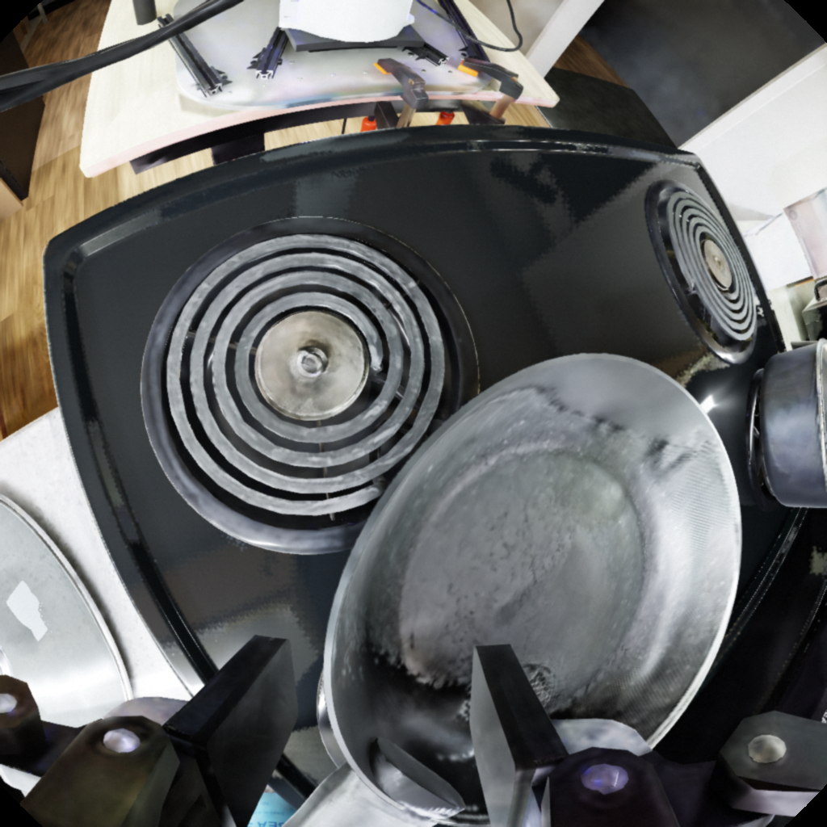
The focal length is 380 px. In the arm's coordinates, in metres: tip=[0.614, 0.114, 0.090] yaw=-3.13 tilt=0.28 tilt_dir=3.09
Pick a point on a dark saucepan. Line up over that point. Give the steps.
Dark saucepan: at (799, 413)
Spot straight below the gripper: (346, 592)
Offset right in the picture ≈ 0.425 m
Offset up in the picture ≈ 0.076 m
Picture right, in the arm's axes = (cos(yaw), sin(yaw)) = (cos(-3.13), sin(-3.13)) = (-1.000, -0.012)
Picture up, in the arm's axes = (-sin(yaw), cos(yaw)) = (0.012, -1.000)
Move = offset right × picture right + offset up × picture up = 0.425 × (-1.000, -0.012) + 0.076 × (0.012, -1.000) = (-0.424, -0.081) m
Target = tip + move = (0.614, 0.114) + (-0.424, -0.081) = (0.190, 0.033) m
Distance to move = √((-0.424)² + (-0.081)²) = 0.432 m
Already lined up (within 0.02 m)? 0.432 ≥ 0.02, so no
